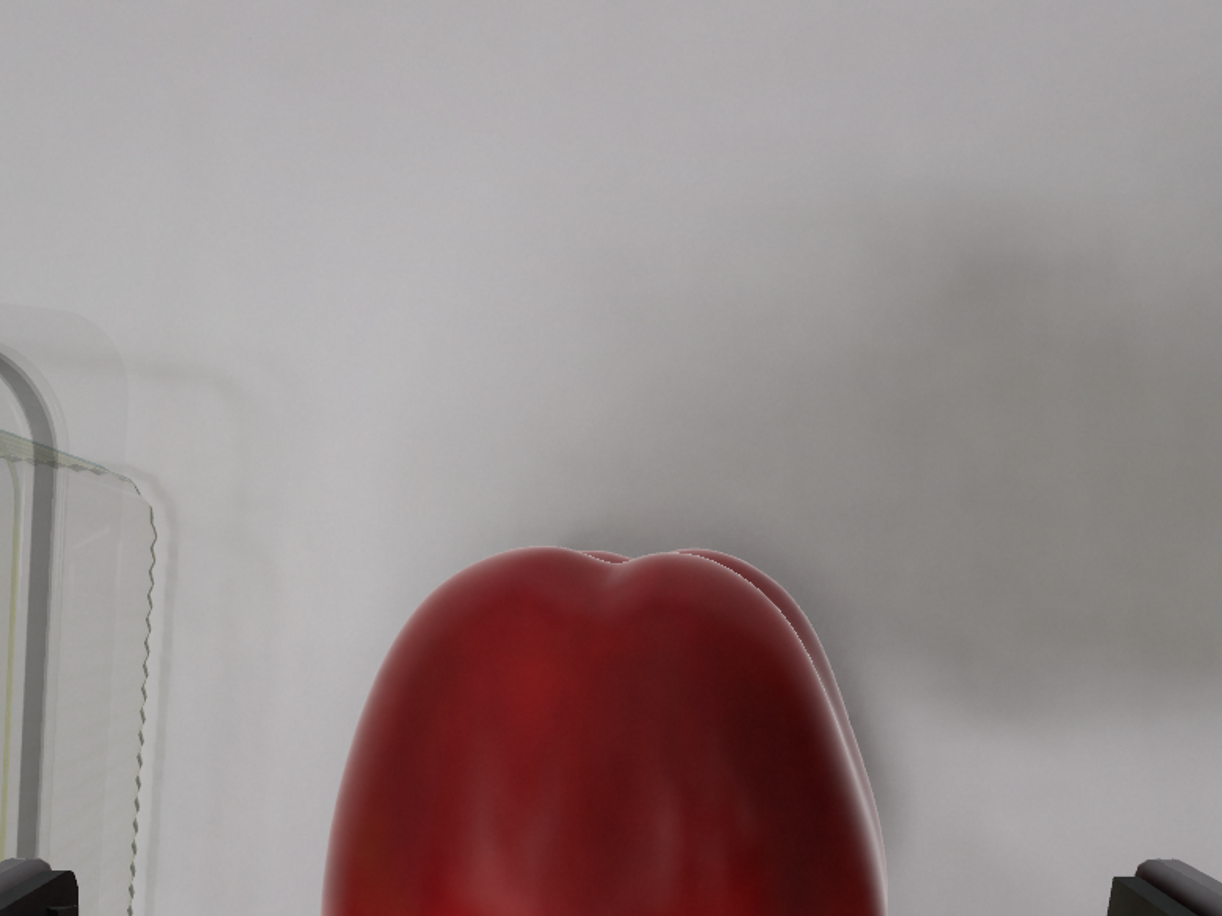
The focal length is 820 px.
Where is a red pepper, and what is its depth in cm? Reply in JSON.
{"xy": [596, 869], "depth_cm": 8.9}
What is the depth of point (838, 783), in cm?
10.0
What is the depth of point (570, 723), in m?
0.096
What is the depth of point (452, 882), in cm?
9.1
